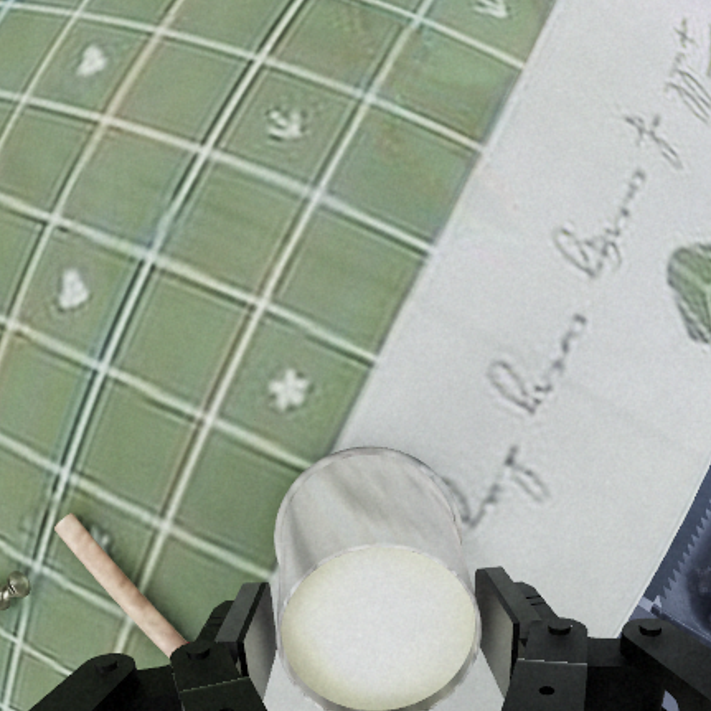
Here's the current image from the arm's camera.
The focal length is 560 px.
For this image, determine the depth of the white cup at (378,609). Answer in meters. 0.128 meters
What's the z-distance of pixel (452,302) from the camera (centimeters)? 21.0 centimeters
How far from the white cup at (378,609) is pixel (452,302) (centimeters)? 12.1 centimeters
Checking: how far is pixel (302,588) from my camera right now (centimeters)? 12.8 centimeters
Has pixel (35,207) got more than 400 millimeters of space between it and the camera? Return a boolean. False
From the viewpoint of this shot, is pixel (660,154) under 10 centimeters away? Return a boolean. False
